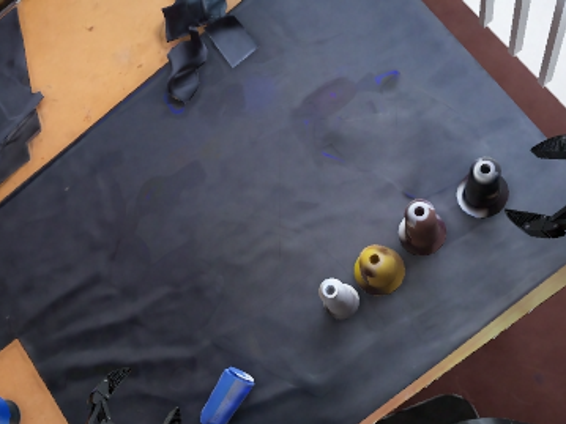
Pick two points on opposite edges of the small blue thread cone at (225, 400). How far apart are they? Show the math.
True size ≈ 5.0 cm
Edge pixels: (211, 393), (238, 407)
Size in pixels = √((238 - 211)² + (407 - 393)²) = 30 px
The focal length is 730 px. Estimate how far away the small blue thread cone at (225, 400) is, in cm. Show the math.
Distance from the camera = focal length · true size / size in pixels = 730 · 5.0 / 30 = 121.7 cm
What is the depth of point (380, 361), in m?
1.196
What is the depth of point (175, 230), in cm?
132.2
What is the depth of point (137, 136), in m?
1.374
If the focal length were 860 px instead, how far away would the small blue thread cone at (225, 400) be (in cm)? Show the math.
Distance from the camera = focal length · true size / size in pixels = 860 · 5.0 / 30 = 143.3 cm
